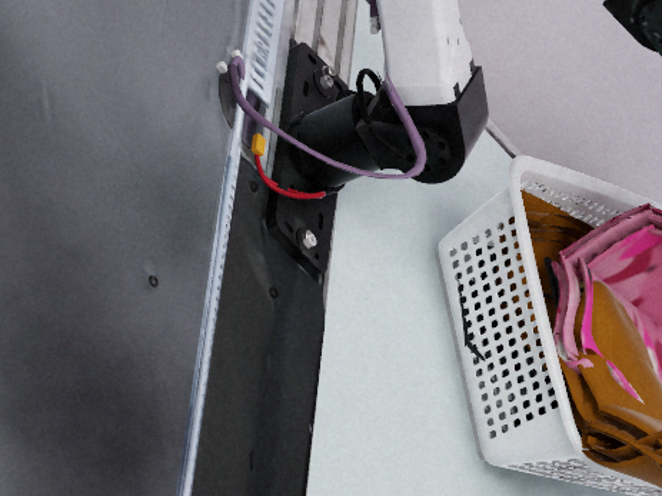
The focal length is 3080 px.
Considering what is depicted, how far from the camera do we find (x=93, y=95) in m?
2.18

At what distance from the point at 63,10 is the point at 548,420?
521mm

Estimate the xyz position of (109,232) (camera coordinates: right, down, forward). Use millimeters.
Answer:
(-154, -11, 2139)

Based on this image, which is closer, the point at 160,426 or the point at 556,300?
the point at 160,426

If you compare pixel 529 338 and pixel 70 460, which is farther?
pixel 529 338

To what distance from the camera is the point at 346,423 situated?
7.593ft

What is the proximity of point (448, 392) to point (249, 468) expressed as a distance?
0.33 m

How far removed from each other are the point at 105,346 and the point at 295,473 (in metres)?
0.21

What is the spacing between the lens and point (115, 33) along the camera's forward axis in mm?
2234

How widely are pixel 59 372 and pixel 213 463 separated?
0.16 m

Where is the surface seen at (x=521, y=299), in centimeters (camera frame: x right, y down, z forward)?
(15.1, 4.1, 244.0)

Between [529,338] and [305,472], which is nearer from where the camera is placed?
[305,472]

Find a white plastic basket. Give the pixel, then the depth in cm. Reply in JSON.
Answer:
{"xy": [558, 443], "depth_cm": 240.5}

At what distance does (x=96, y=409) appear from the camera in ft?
6.74

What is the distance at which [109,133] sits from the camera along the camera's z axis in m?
2.18

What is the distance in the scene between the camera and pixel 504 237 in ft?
8.15

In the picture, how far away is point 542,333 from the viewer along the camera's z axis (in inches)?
94.40

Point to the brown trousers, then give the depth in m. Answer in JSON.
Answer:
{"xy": [658, 443], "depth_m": 2.345}

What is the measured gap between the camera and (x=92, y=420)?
2.04 m
